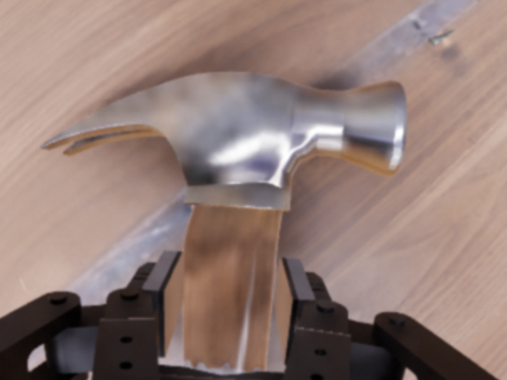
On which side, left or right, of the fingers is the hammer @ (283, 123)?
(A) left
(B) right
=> (B) right
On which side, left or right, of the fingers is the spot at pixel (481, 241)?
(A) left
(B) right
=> (B) right
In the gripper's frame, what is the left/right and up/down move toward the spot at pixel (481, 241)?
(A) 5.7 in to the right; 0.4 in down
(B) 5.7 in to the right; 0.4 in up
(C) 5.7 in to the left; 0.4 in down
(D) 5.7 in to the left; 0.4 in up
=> (A) 5.7 in to the right; 0.4 in down
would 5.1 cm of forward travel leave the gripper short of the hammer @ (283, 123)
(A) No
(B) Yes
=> (A) No
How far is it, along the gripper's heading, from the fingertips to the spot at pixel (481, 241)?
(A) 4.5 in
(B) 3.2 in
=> (B) 3.2 in
